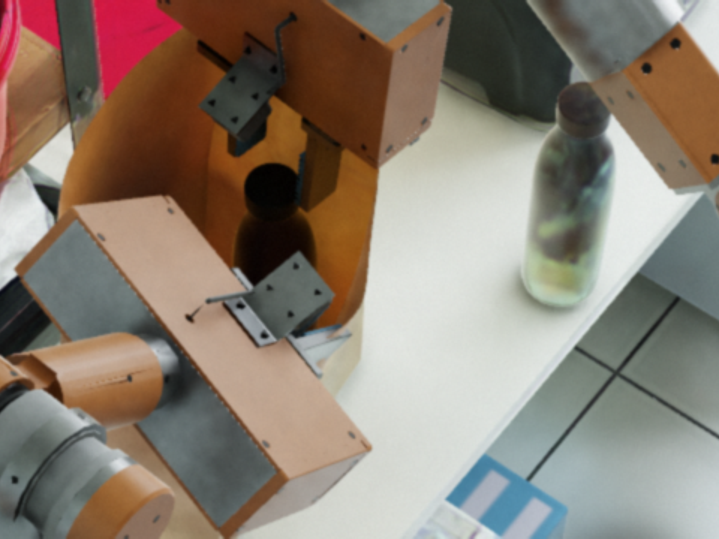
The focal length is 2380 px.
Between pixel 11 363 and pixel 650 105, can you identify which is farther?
pixel 650 105

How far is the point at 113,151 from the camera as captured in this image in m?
1.266

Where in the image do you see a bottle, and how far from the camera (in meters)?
[568, 238], 1.426 meters

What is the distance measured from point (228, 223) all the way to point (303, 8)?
301 millimetres

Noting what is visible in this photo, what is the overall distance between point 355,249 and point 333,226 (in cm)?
2.0

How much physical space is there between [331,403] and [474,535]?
680mm

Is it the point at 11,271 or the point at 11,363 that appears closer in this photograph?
the point at 11,363

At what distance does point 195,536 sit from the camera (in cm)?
133.7

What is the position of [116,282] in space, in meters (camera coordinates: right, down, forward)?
(-0.107, 0.006, 1.047)

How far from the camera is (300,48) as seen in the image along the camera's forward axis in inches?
46.37

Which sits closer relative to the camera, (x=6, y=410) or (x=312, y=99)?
(x=6, y=410)

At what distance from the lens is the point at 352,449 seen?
1080 millimetres

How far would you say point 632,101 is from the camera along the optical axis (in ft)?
3.610

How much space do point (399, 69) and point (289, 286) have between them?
0.402 feet

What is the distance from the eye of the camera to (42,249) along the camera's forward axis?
1062 millimetres

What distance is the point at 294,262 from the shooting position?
1102 mm

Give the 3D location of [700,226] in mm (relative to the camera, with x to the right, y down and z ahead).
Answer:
(337, -42, 2358)

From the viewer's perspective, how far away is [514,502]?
220.2 cm
